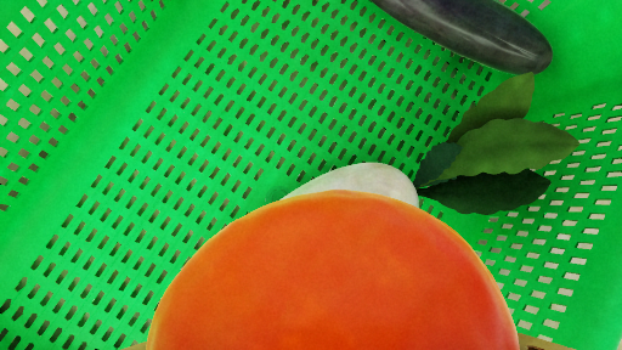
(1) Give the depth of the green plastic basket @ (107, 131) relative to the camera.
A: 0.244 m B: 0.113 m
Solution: A: 0.244 m
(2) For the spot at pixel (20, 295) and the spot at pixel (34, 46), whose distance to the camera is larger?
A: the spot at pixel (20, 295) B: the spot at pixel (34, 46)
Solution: A: the spot at pixel (20, 295)
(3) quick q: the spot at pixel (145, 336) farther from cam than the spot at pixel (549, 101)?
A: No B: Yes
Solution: A: No
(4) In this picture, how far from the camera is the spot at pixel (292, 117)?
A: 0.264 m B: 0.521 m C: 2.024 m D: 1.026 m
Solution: A: 0.264 m
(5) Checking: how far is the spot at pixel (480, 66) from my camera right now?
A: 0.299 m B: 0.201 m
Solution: A: 0.299 m
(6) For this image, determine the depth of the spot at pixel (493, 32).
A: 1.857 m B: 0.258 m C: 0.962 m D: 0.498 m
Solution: B: 0.258 m
